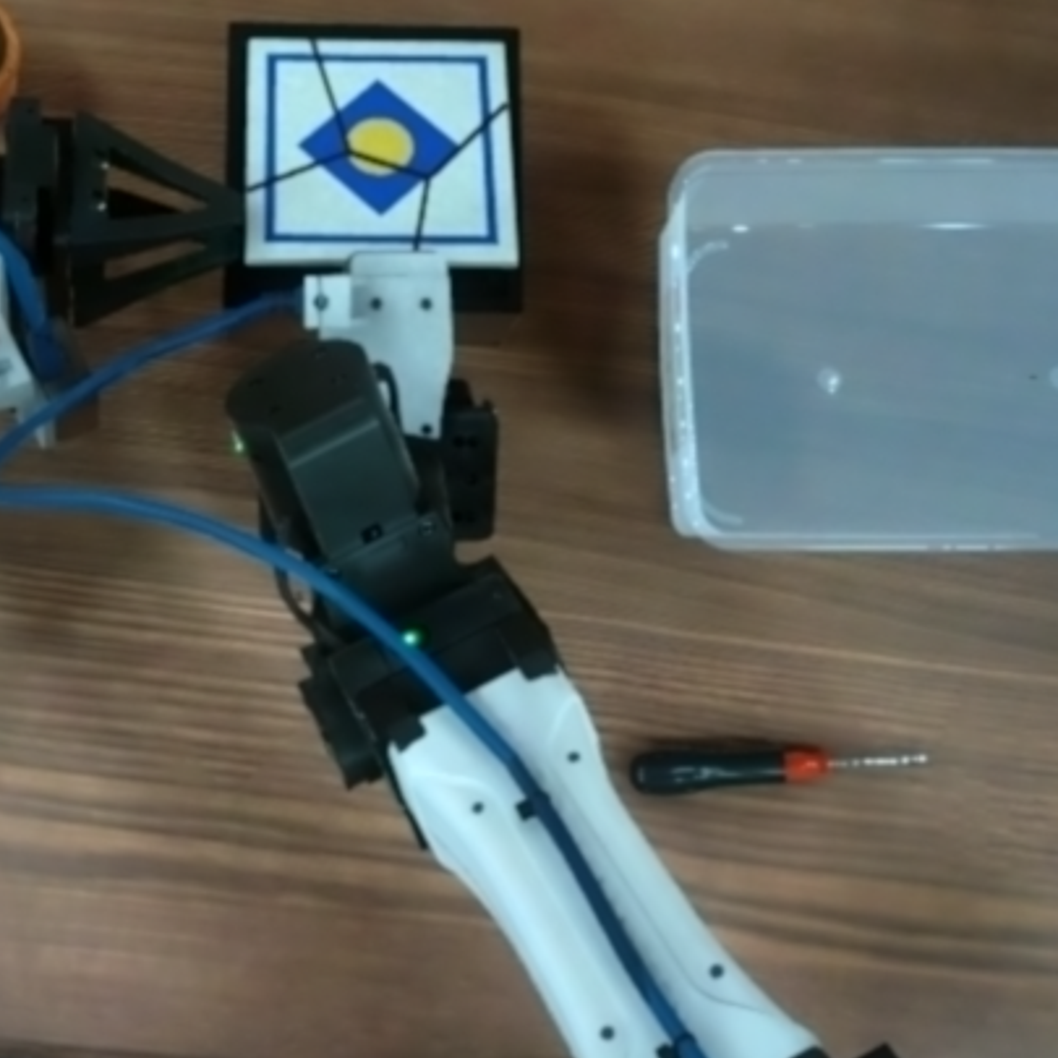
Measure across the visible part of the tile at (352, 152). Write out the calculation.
True size ≈ 11.9 cm
Opposite edges: (248, 152), (509, 152)
Apparent size = 509 - 248 = 261 px
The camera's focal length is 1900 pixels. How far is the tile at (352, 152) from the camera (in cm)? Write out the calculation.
Distance = focal length × true size / apparent size = 1900 × 11.9 / 261 = 86.6 cm
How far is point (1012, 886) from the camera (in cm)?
91.9
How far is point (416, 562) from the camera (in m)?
0.68
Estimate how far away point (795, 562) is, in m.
0.94
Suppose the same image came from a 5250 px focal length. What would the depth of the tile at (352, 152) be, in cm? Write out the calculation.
Distance = focal length × true size / apparent size = 5250 × 11.9 / 261 = 239.4 cm
